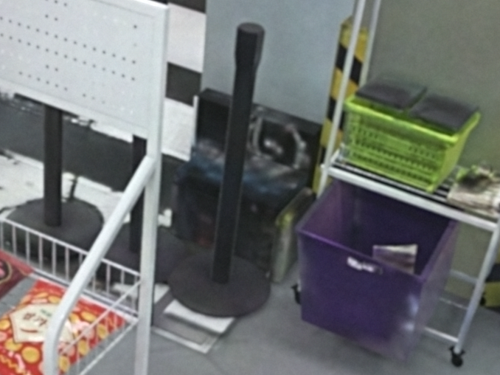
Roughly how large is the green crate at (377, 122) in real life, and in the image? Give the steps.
Real size ≈ 37.0 cm
Edge pixels: (342, 108), (460, 152)
Size in the image = √((460 - 342)² + (152 - 108)²) = 126 px
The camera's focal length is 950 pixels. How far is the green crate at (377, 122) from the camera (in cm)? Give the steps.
Distance from the camera = focal length · real size / size in the image = 950 · 37.0 / 126 = 279.0 cm
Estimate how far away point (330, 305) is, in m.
2.70
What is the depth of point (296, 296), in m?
2.98
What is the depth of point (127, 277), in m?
2.99
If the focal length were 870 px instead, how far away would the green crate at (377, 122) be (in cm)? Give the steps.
Distance from the camera = focal length · real size / size in the image = 870 · 37.0 / 126 = 255.5 cm
